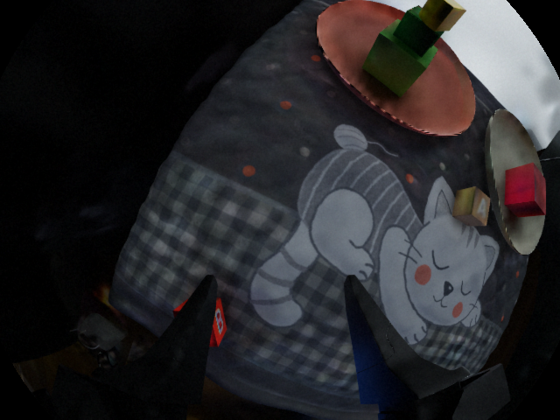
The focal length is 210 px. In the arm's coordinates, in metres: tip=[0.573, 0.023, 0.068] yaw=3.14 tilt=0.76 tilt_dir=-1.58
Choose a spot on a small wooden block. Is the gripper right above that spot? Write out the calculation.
Small wooden block: at (465, 201)
Where the gripper would land: (280, 265)
Error right in the picture ≈ 0.175 m
Error up in the picture ≈ 0.049 m
Picture right, in the arm's axes = (cos(yaw), sin(yaw)) = (cos(3.14), sin(3.14)) = (-1.000, 0.002)
Picture up, in the arm's axes = (-sin(yaw), cos(yaw)) = (-0.002, -1.000)
Move = error right * picture right + error up * picture up = 0.175 * (-1.000, 0.002) + 0.049 * (-0.002, -1.000) = (-0.175, -0.049) m
Target = tip + move = (0.573, 0.023) + (-0.175, -0.049) = (0.398, -0.026) m
Length of the move = sqrt((-0.175)^2 + (-0.049)^2) = 0.182 m
Lined up (within 0.02 m)? 0.182 >= 0.02, so no
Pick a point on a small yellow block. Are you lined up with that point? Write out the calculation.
Small yellow block: at (432, 24)
Where the gripper would land: (280, 265)
Error right in the picture ≈ 0.112 m
Error up in the picture ≈ 0.173 m
Picture right, in the arm's axes = (cos(yaw), sin(yaw)) = (cos(3.14), sin(3.14)) = (-1.000, 0.002)
Picture up, in the arm's axes = (-sin(yaw), cos(yaw)) = (-0.002, -1.000)
Move = error right * picture right + error up * picture up = 0.112 * (-1.000, 0.002) + 0.173 * (-0.002, -1.000) = (-0.112, -0.173) m
Target = tip + move = (0.573, 0.023) + (-0.112, -0.173) = (0.461, -0.150) m
Length of the move = sqrt((-0.112)^2 + (-0.173)^2) = 0.206 m
Lined up (within 0.02 m)? 0.206 >= 0.02, so no
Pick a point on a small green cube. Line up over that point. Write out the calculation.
Small green cube: at (404, 31)
Where the gripper would land: (280, 265)
Error right in the picture ≈ 0.102 m
Error up in the picture ≈ 0.185 m
Picture right, in the arm's axes = (cos(yaw), sin(yaw)) = (cos(3.14), sin(3.14)) = (-1.000, 0.002)
Picture up, in the arm's axes = (-sin(yaw), cos(yaw)) = (-0.002, -1.000)
Move = error right * picture right + error up * picture up = 0.102 * (-1.000, 0.002) + 0.185 * (-0.002, -1.000) = (-0.102, -0.185) m
Target = tip + move = (0.573, 0.023) + (-0.102, -0.185) = (0.471, -0.162) m
Length of the move = sqrt((-0.102)^2 + (-0.185)^2) = 0.211 m
Lined up already (within 0.02 m)? 0.211 >= 0.02, so no
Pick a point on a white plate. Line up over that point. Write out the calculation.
White plate: at (507, 146)
Where the gripper would land: (280, 265)
Error right in the picture ≈ 0.324 m
Error up in the picture ≈ 0.133 m
Picture right, in the arm's axes = (cos(yaw), sin(yaw)) = (cos(3.14), sin(3.14)) = (-1.000, 0.002)
Picture up, in the arm's axes = (-sin(yaw), cos(yaw)) = (-0.002, -1.000)
Move = error right * picture right + error up * picture up = 0.324 * (-1.000, 0.002) + 0.133 * (-0.002, -1.000) = (-0.324, -0.132) m
Target = tip + move = (0.573, 0.023) + (-0.324, -0.132) = (0.249, -0.109) m
Length of the move = sqrt((-0.324)^2 + (-0.132)^2) = 0.350 m
Lined up already (within 0.02 m)? 0.350 >= 0.02, so no
